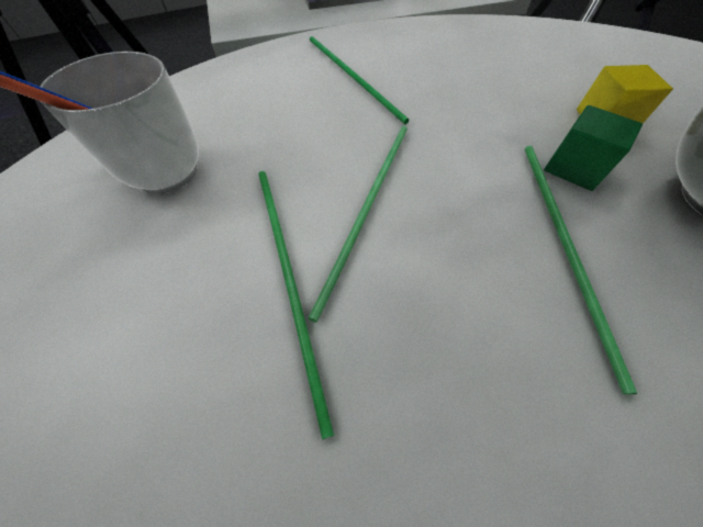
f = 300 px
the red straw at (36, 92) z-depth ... 21.0 cm
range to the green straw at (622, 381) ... 20.1 cm
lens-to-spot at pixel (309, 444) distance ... 18.9 cm
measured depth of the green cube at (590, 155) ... 27.8 cm
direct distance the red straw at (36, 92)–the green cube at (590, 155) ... 44.5 cm
